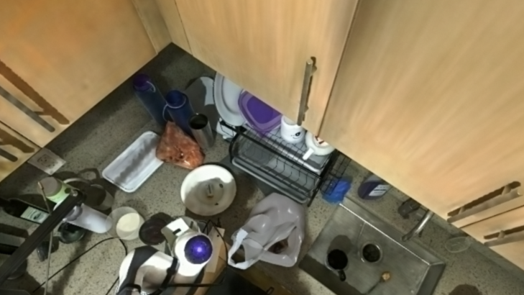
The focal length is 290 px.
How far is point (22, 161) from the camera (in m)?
0.658
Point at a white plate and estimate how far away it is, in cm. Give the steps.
Position in the image: (216, 175)
Edge pixels: (180, 190), (236, 190)
Size in the image = 236 − 180 = 56 px
Actual size ≈ 23.1 cm
Distance from the camera = focal length × actual size ÷ size in the image = 290 × 23.1 ÷ 56 = 119.6 cm
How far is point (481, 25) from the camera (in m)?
0.339
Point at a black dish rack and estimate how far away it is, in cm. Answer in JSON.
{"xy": [351, 175], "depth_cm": 130.4}
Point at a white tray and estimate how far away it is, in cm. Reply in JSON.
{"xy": [128, 170], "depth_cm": 125.9}
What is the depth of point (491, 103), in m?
0.405
